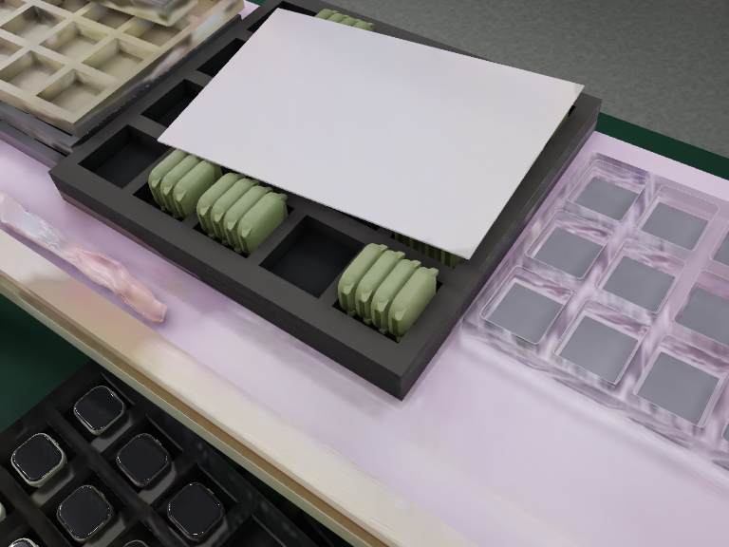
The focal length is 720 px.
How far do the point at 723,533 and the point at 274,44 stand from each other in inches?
21.61

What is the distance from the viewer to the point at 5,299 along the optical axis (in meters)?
0.911

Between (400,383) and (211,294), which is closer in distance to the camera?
(400,383)

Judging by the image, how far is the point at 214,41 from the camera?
29.29 inches

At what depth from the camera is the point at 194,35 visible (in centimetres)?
73.0

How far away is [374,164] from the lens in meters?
0.582

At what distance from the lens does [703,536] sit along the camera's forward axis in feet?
1.472

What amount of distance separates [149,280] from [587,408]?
0.360 metres

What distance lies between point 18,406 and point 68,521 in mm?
252

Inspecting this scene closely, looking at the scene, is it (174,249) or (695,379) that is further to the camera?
(174,249)

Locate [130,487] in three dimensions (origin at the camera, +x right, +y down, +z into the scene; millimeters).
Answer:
(-204, 186, 627)

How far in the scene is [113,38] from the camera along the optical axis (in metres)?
0.725

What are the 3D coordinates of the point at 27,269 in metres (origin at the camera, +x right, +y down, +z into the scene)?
(-0.280, -0.004, 0.597)

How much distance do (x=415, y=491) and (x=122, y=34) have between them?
53.8cm

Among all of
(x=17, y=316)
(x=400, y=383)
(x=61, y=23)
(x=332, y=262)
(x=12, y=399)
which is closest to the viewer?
(x=400, y=383)

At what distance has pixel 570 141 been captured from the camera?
0.621 m

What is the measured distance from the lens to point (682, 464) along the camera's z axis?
1.566ft
